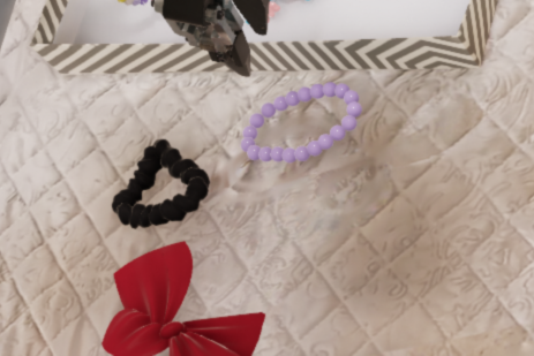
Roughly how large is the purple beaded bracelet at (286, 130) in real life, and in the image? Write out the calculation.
Actual span ≈ 8.2 cm
Edge pixels: (243, 150), (358, 98)
Span in the image = √((358 − 243)² + (150 − 98)²) = 126 px
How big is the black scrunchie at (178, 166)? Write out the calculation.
Actual span ≈ 5.1 cm
Edge pixels: (140, 225), (184, 159)
Span in the image = √((184 − 140)² + (225 − 159)²) = 79 px
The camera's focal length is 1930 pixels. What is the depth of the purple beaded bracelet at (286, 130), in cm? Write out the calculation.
Distance = focal length × actual span ÷ span in the image = 1930 × 8.2 ÷ 126 = 125.6 cm
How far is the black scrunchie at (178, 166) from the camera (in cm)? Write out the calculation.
Distance = focal length × actual span ÷ span in the image = 1930 × 5.1 ÷ 79 = 124.6 cm
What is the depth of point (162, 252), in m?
1.192
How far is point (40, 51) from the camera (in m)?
1.336
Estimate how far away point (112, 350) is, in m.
1.157
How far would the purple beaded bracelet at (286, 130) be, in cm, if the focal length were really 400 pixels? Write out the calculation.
Distance = focal length × actual span ÷ span in the image = 400 × 8.2 ÷ 126 = 26.0 cm
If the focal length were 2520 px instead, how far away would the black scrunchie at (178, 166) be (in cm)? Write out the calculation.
Distance = focal length × actual span ÷ span in the image = 2520 × 5.1 ÷ 79 = 162.7 cm
